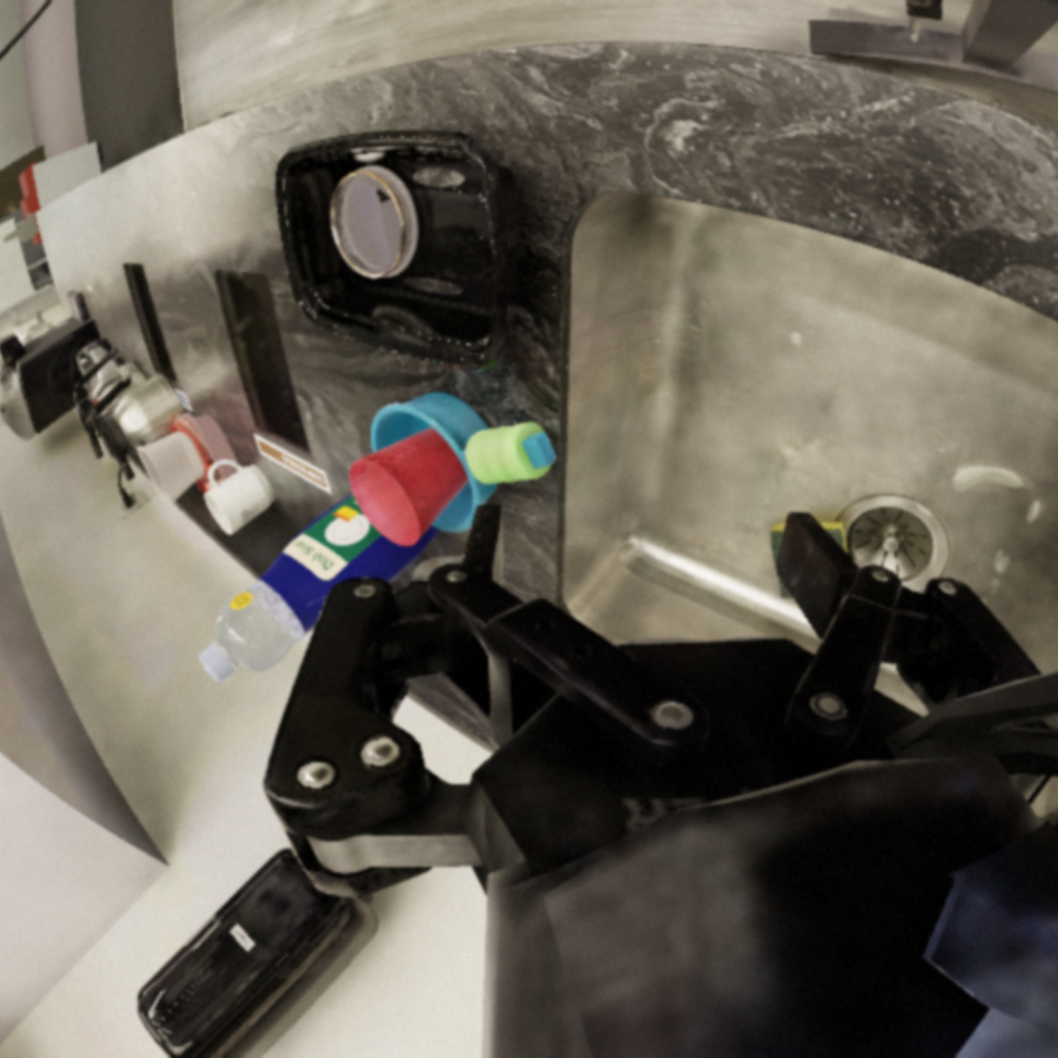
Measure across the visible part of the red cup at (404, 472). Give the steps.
Real span ≈ 6.9 cm
Edges: (390, 444), (430, 525)
Span in the image = √((430 - 390)² + (525 - 444)²) = 90 px
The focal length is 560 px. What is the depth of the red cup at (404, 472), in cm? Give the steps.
Depth = focal length × real span / span in the image = 560 × 6.9 / 90 = 42.9 cm
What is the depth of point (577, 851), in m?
0.061
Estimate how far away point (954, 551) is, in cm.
40.9
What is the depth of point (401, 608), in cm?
11.3
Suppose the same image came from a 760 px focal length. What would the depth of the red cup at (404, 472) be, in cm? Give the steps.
Depth = focal length × real span / span in the image = 760 × 6.9 / 90 = 58.3 cm
